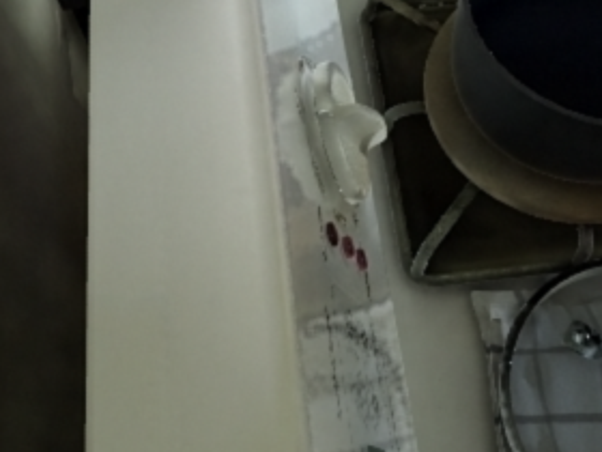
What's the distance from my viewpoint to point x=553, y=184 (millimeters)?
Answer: 480 mm
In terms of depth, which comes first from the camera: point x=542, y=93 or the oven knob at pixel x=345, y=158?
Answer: the oven knob at pixel x=345, y=158
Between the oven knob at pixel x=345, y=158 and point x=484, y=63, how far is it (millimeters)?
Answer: 172 mm
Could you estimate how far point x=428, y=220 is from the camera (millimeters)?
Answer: 532 mm
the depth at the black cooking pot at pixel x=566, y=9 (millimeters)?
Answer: 522 mm
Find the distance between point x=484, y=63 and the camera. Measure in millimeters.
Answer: 421 mm
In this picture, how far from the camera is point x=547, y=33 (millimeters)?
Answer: 516 mm
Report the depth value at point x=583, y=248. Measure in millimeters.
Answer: 482 mm
